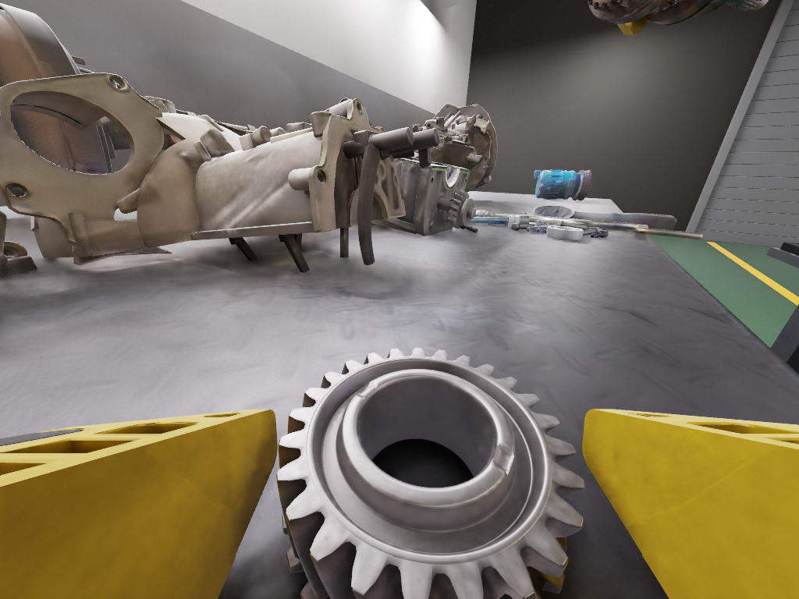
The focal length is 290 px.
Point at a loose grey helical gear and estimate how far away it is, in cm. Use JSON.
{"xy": [347, 536], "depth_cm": 4.7}
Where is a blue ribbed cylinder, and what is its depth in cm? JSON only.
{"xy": [577, 188], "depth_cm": 125.1}
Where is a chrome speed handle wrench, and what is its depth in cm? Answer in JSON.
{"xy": [660, 232], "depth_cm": 52.2}
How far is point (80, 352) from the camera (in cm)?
14.0
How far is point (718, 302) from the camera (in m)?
0.229
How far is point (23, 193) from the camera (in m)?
0.417
